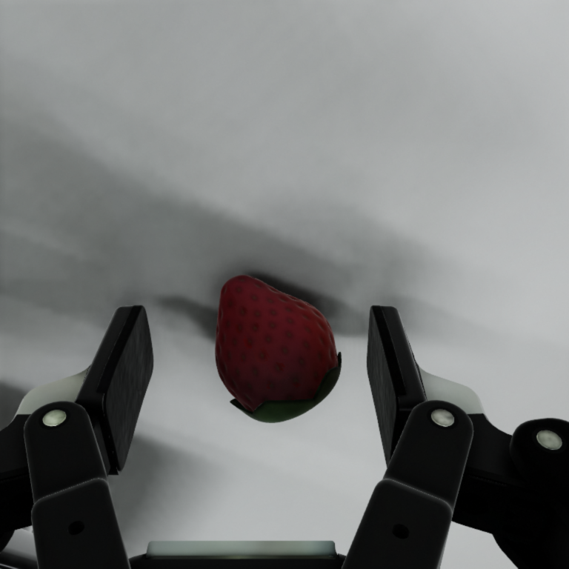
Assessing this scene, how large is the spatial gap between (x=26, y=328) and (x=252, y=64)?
10.4 centimetres

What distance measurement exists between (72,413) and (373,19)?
0.314 ft

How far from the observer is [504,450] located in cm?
11.4

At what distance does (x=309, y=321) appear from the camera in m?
0.148

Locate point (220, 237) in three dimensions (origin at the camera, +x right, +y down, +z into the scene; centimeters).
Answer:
(-1.6, -1.2, 15.1)

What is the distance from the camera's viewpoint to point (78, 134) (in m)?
0.133

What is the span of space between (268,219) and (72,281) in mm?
58

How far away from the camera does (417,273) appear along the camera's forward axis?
157 millimetres

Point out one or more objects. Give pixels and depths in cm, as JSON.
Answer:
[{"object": "strawberry", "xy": [258, 321], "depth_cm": 14.5}]

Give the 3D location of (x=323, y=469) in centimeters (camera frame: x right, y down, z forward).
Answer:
(1.4, 6.8, 22.2)

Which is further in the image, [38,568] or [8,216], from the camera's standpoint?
[8,216]

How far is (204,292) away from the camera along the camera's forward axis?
163 mm

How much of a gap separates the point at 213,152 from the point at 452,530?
197 mm

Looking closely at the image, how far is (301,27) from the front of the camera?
0.116 m

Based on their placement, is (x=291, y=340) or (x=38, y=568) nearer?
(x=38, y=568)

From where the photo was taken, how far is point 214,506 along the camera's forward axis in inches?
9.52

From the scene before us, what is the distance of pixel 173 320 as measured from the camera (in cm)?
17.1

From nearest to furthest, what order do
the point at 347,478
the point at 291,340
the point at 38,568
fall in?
1. the point at 38,568
2. the point at 291,340
3. the point at 347,478
